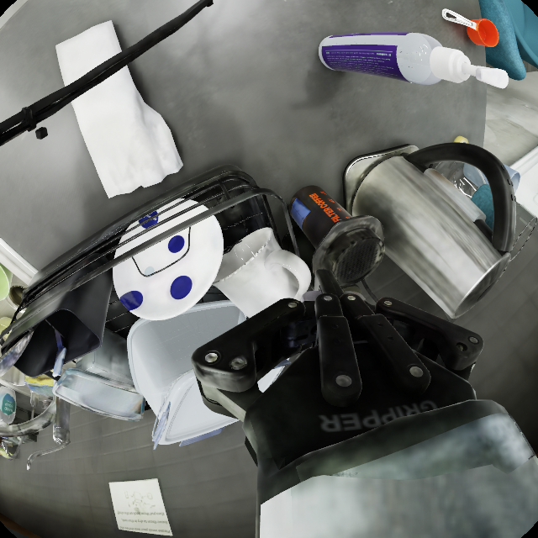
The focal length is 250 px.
Q: which direction should the robot hand go, and how much, to face the purple pump bottle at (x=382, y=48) straight on
A: Right 57 millimeters; up 186 millimeters
Q: Ignoring left-right and up-down, how far ahead of the fingers along the tool axis is the white plate at (x=207, y=248)?
A: Around 94 millimeters
Q: hand lined up w/ the dark coffee maker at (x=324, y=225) to within 10 millimeters?
A: No
Q: lateral/vertical alignment correction for the lid at (x=190, y=426)
A: Left 139 millimeters; down 226 millimeters
